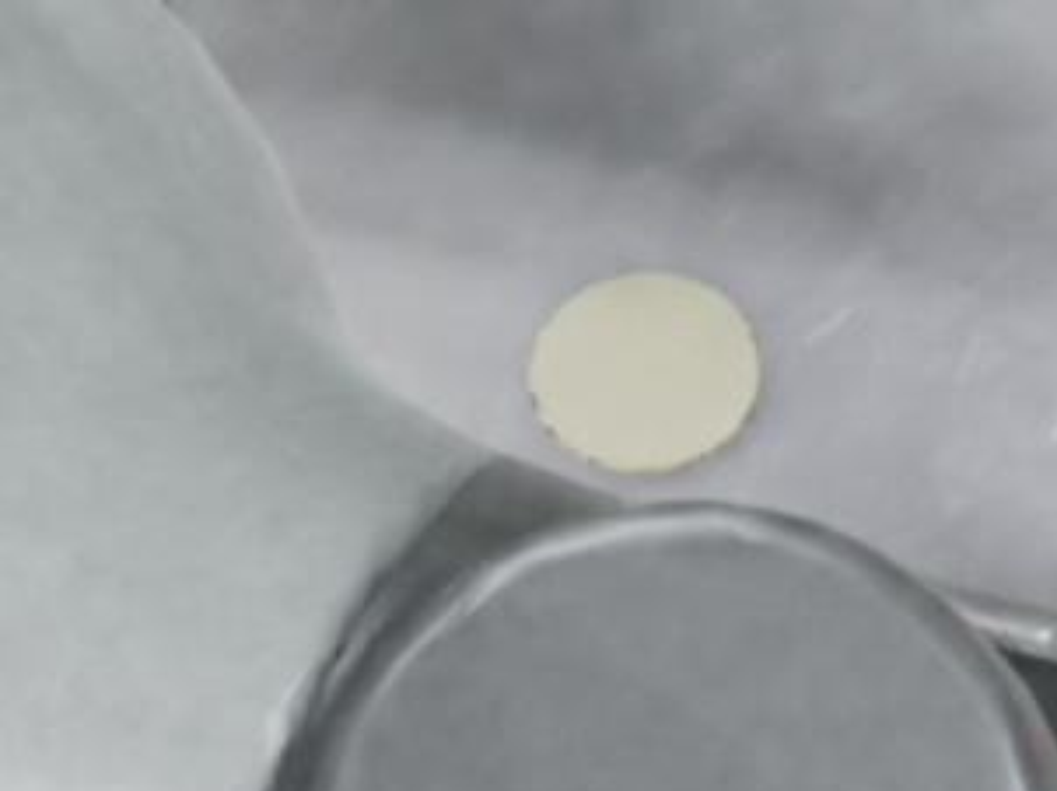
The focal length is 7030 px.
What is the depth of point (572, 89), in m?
1.382
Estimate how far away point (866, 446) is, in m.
1.346
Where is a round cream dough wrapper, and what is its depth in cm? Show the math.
Pixel: (645, 355)
Edges: (529, 372), (762, 372)
Span in pixels = 762 - 529 = 233 px
Real span ~ 4.5 cm
Distance from the camera = focal length * real span / span in pixels = 7030 * 4.5 / 233 = 135.8 cm
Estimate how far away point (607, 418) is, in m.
1.346
